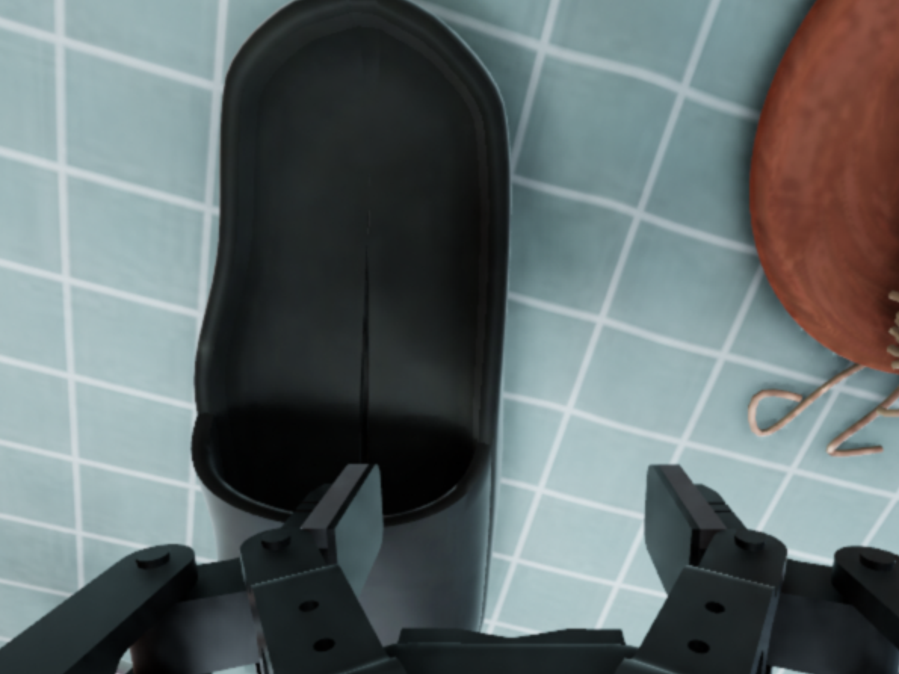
Q: fingertips—pixel (444, 322) distance?
A: Something like 71mm.
Q: Need to align with pixel (827, 250): what's my horizontal and vertical correction?
A: 104mm to the right and 59mm up, then it's aligned.
Q: What's the approach distance from the fingertips to pixel (827, 250)?
A: Still 71mm.
